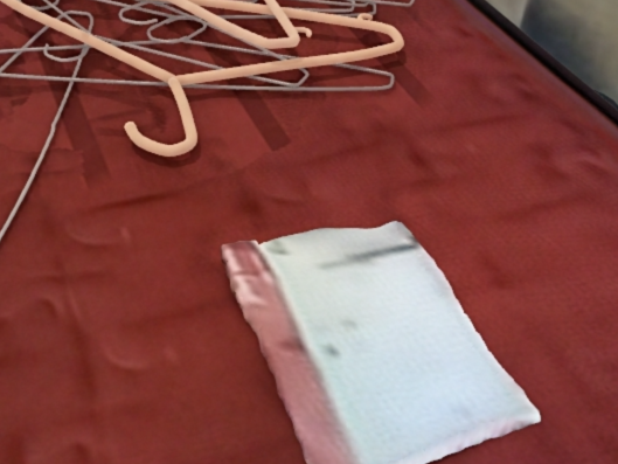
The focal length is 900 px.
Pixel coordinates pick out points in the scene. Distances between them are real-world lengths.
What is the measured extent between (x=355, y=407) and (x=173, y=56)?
40.2cm

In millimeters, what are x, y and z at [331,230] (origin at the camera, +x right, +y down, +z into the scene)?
(16, -1, 645)

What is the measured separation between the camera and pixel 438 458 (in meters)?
0.498

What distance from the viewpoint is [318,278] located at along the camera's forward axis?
23.67 inches

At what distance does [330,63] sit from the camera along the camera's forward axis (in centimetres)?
79.2

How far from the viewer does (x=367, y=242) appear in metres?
0.633

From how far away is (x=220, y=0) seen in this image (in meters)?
0.846

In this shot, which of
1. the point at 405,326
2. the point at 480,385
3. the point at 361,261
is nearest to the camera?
the point at 480,385

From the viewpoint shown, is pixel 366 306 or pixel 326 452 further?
pixel 366 306

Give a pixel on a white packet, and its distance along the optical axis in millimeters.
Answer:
(376, 293), 595 millimeters

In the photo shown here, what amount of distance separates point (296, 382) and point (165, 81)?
33.1 cm

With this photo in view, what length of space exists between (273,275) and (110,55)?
11.81 inches

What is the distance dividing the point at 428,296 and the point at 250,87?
0.274 metres

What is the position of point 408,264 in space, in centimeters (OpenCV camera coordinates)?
(6.8, 2.3, 61.7)

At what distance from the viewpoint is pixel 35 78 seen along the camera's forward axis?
77.1 centimetres

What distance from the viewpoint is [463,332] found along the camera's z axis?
57.1 centimetres

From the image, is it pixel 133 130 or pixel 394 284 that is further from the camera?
pixel 133 130

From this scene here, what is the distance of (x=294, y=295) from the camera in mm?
587
